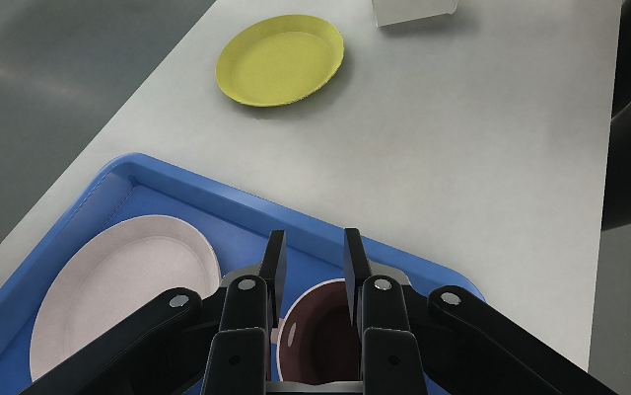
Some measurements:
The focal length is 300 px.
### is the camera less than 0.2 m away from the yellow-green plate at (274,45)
no

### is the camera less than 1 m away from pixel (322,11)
yes

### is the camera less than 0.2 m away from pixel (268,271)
yes

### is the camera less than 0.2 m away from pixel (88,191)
no

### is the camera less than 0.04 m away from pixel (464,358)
no

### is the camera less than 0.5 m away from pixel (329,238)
yes

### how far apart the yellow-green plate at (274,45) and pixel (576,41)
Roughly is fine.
0.39 m

